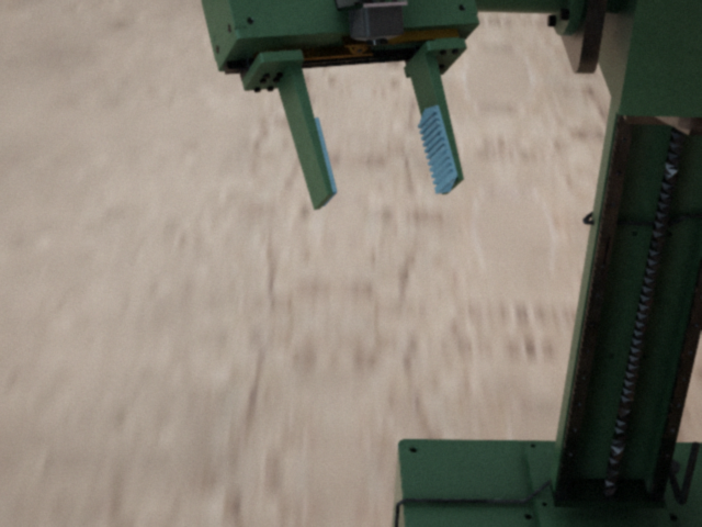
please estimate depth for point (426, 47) approx. 82.6cm
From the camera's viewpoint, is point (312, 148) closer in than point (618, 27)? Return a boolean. true
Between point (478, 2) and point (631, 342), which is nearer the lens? point (478, 2)
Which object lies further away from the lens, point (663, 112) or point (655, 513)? point (655, 513)
